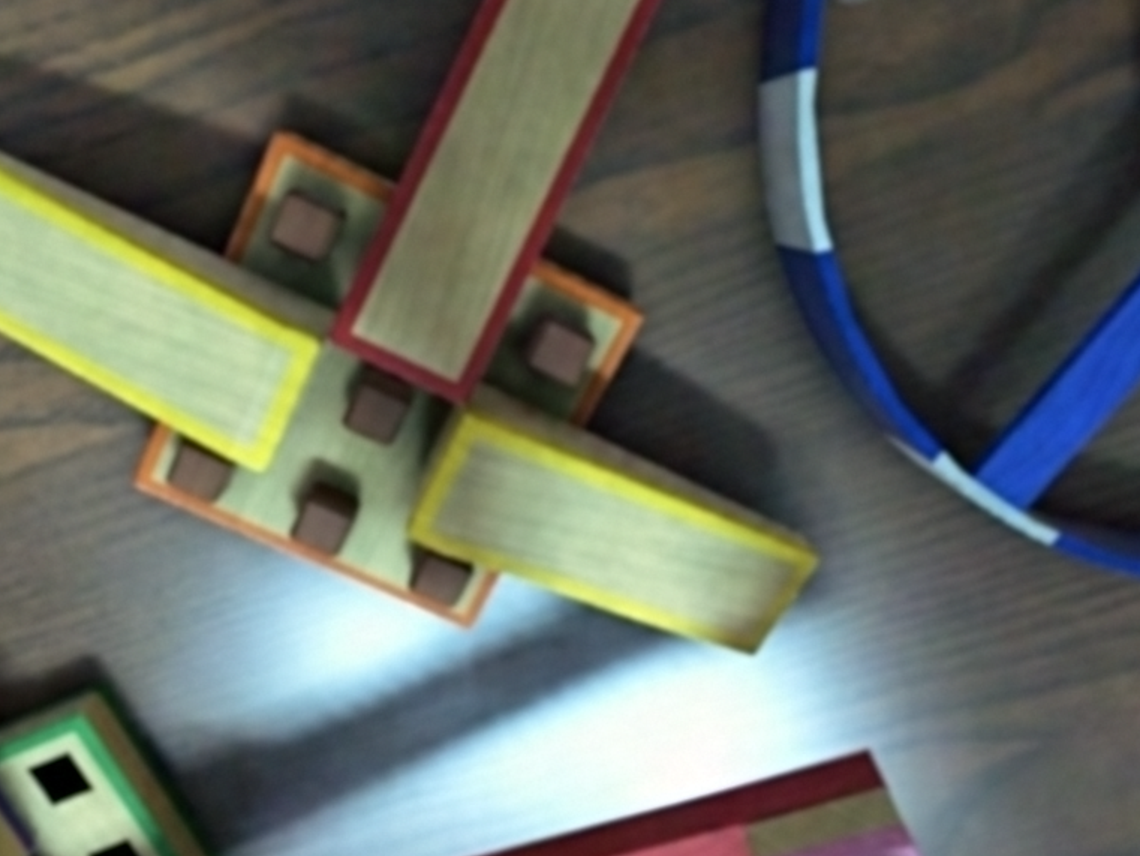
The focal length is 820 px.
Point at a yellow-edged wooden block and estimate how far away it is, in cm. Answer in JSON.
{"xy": [56, 281], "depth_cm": 17.3}
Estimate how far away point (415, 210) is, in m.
0.16
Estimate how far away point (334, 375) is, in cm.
20.1
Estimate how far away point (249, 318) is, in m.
0.17
